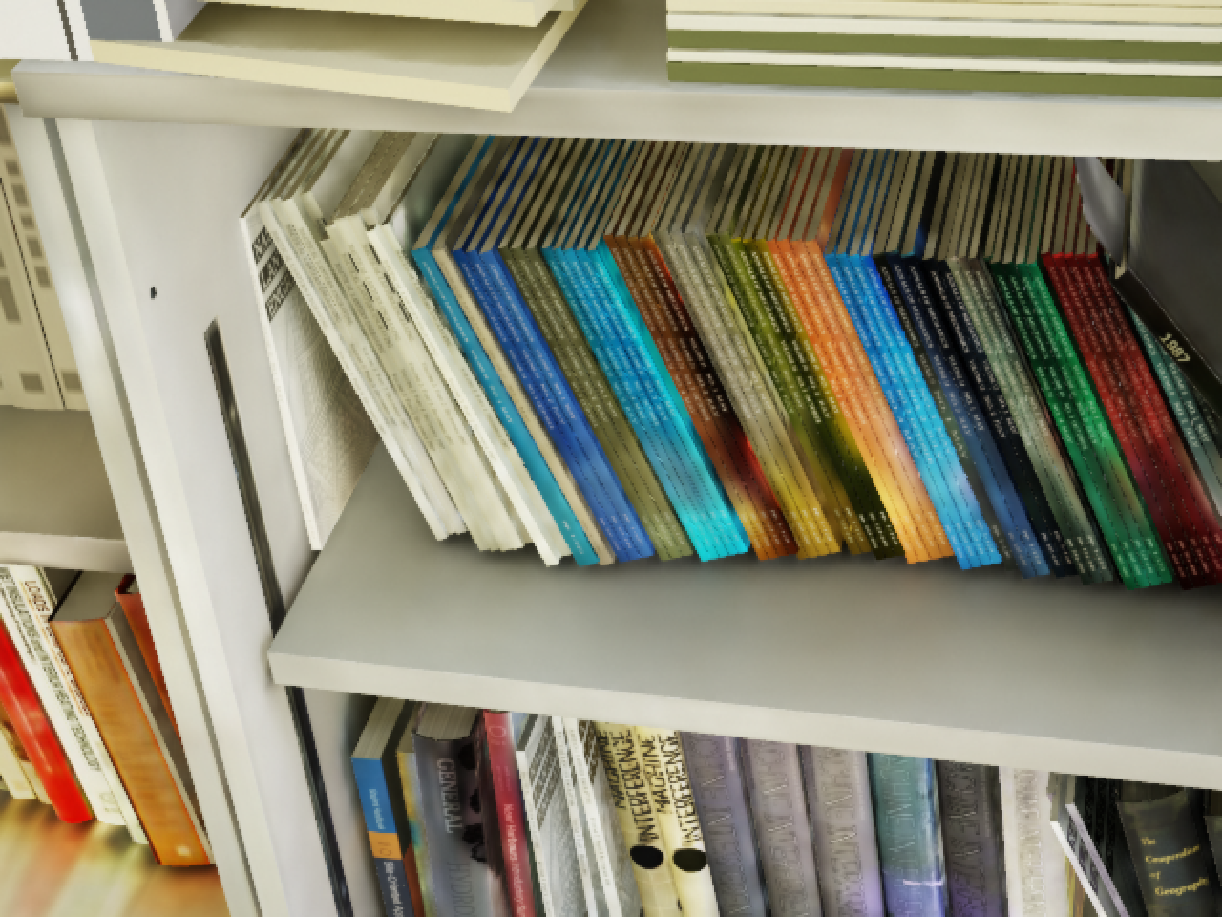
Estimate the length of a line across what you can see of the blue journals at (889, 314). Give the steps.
Real size ≈ 22.1 cm
Opposite edges: (851, 162), (943, 528)
Size in pixels = √((943 - 851)² + (528 - 162)²) = 377 px
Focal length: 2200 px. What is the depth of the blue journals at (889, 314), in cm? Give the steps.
Depth = focal length × real size / size in pixels = 2200 × 22.1 / 377 = 129.0 cm
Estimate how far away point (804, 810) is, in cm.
147.0
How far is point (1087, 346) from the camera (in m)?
1.200
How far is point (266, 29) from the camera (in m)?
1.009
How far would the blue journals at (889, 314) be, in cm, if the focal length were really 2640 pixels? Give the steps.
Depth = focal length × real size / size in pixels = 2640 × 22.1 / 377 = 154.8 cm
